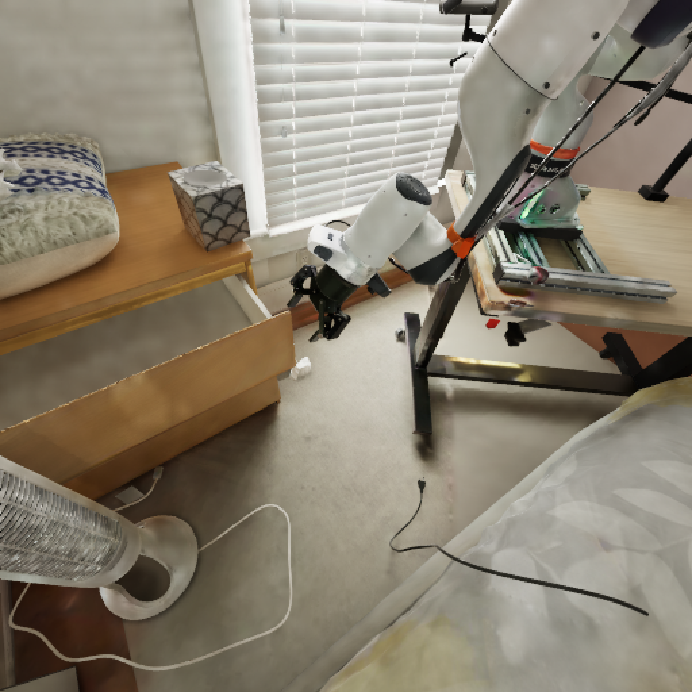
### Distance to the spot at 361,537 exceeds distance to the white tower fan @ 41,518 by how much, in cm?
Roughly 59.3 cm.

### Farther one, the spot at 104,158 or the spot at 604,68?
The spot at 104,158.

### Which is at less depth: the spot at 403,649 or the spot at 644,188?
The spot at 403,649.

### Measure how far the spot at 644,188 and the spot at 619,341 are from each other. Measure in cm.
Roughly 75.4 cm.

